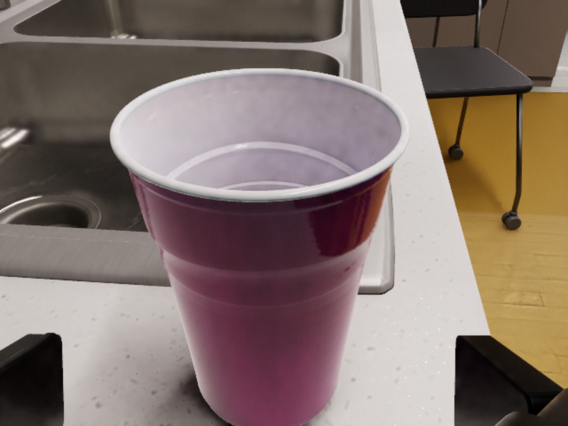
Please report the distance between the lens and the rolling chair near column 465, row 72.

The depth is 170.9 centimetres.

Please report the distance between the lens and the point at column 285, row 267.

The depth is 15.7 centimetres.

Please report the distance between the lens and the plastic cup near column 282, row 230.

The depth is 14.7 centimetres.

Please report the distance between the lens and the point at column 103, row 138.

The depth is 69.5 centimetres.

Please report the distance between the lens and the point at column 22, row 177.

The depth is 63.5 centimetres.

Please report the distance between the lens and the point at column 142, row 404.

The depth is 22.9 centimetres.

